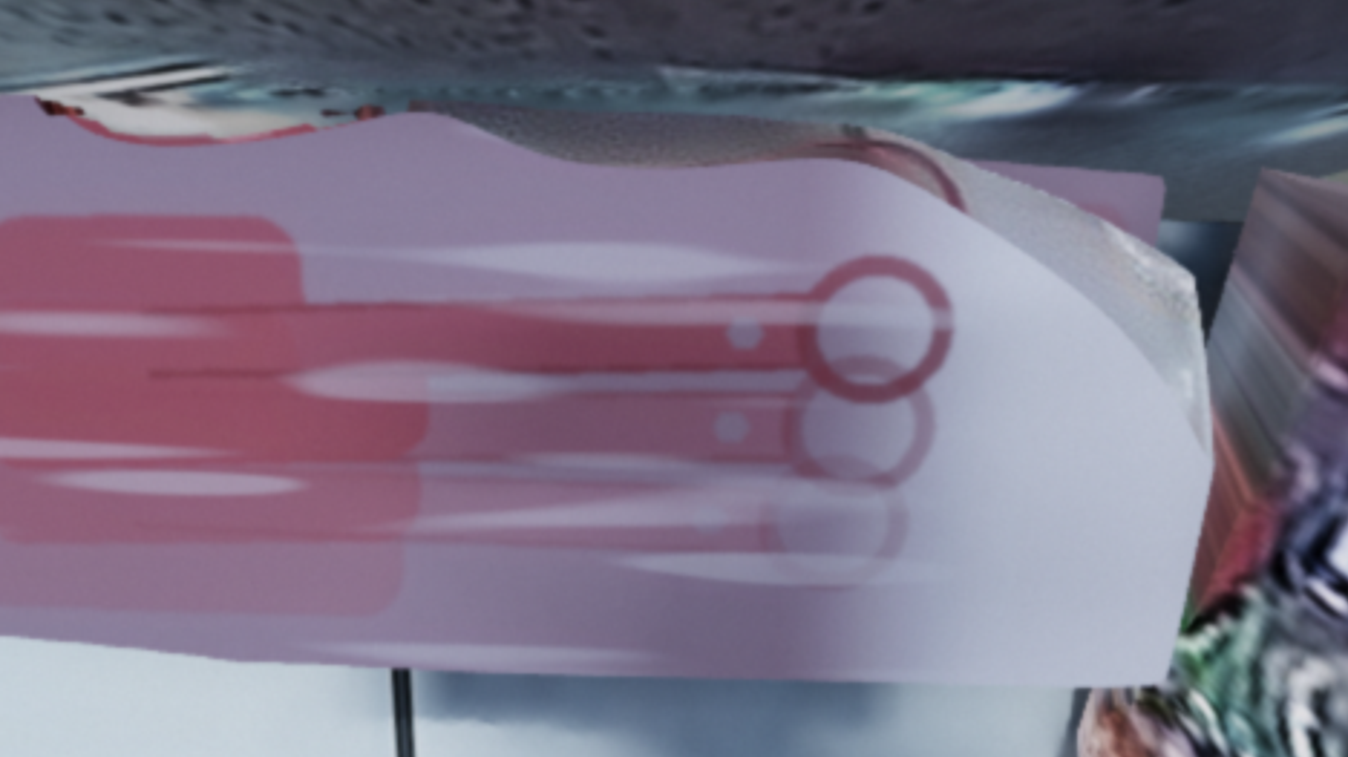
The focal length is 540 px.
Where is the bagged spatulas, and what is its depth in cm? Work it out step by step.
Position in the image: (565, 398)
Edge pixels: (539, 673), (554, 109)
Apparent size = √((554 - 539)² + (673 - 109)²) = 564 px
Physical size ≈ 12.6 cm
Depth = focal length × physical size / apparent size = 540 × 12.6 / 564 = 12.1 cm
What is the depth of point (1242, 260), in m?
0.133
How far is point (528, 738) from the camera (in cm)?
16.7
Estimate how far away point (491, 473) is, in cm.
12.1
